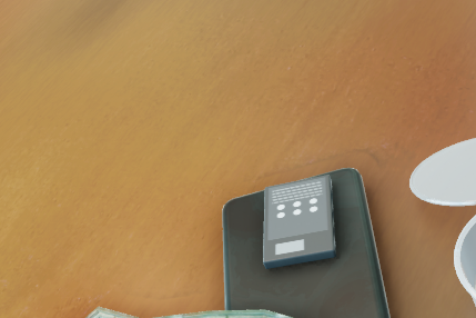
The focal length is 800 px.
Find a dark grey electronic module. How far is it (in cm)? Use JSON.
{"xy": [312, 228], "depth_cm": 39.2}
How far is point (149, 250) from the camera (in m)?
0.447
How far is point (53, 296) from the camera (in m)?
0.445
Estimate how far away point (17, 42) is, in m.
0.665
